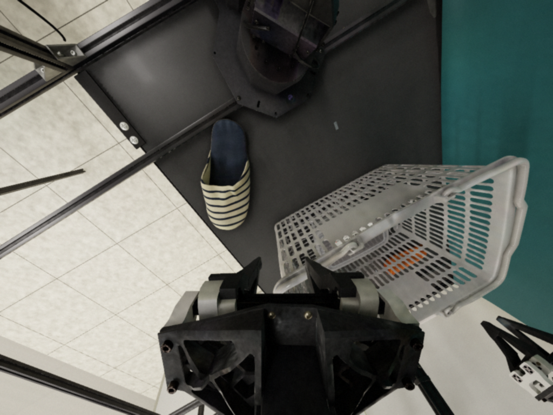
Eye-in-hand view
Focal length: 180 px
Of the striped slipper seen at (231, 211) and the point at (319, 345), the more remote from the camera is the striped slipper seen at (231, 211).
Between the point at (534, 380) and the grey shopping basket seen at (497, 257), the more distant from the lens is the grey shopping basket seen at (497, 257).
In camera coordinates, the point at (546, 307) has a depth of 53.2 centimeters.
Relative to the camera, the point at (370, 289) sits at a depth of 12.2 centimeters.
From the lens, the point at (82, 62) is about 30.0 centimeters away.
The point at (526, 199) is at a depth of 44.3 centimeters.
